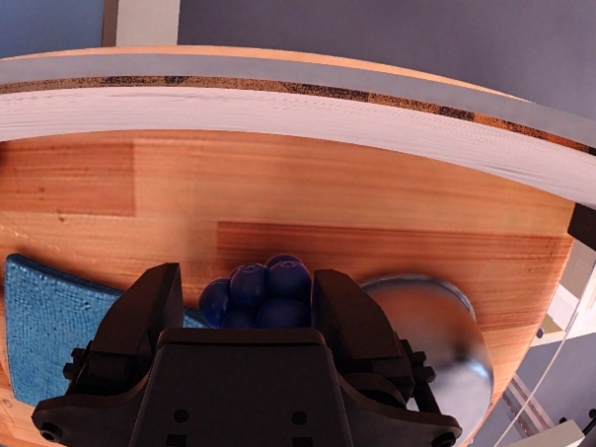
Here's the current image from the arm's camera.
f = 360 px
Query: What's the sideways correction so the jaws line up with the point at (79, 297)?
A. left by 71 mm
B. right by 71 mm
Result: A.
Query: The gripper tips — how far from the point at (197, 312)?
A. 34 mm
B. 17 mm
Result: A.
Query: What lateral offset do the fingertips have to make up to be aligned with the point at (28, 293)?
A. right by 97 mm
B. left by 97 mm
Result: B.
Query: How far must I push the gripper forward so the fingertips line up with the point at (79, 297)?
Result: 8 mm.
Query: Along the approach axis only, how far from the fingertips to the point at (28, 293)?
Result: 6 mm.
